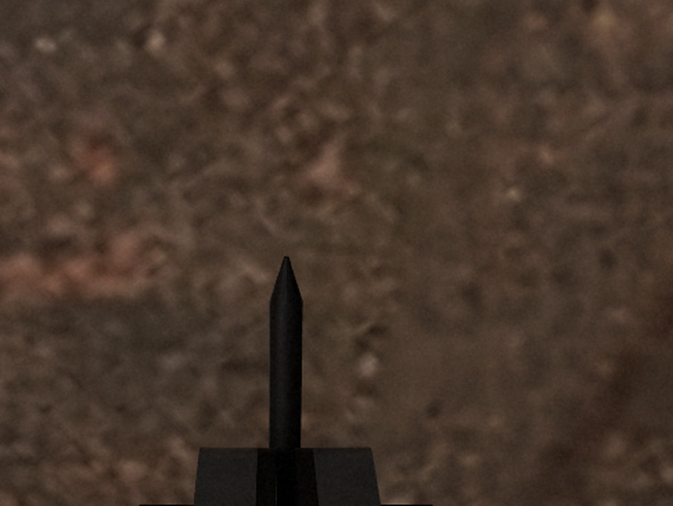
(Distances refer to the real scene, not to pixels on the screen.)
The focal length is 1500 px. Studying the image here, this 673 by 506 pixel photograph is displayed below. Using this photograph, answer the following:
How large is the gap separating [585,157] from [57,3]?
0.077m

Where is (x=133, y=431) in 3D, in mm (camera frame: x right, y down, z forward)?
(-32, 28, 236)

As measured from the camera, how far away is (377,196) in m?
0.219

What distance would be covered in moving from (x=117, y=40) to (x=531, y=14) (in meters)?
0.057

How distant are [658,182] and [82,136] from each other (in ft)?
0.273

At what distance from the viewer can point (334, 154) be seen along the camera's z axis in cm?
21.5

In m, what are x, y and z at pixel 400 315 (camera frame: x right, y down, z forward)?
(0.010, 0.009, 0.228)

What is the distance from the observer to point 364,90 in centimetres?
21.1

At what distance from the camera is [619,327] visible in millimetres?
231

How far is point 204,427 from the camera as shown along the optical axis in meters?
0.237

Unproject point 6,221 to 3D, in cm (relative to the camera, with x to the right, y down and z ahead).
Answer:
(-4.8, -0.5, 21.8)

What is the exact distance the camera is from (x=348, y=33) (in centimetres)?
20.7

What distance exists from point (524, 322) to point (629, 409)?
0.024 meters

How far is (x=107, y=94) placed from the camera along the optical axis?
210mm

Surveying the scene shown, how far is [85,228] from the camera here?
0.219 m

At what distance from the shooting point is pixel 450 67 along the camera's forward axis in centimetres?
21.0

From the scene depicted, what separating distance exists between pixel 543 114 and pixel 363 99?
0.026 m
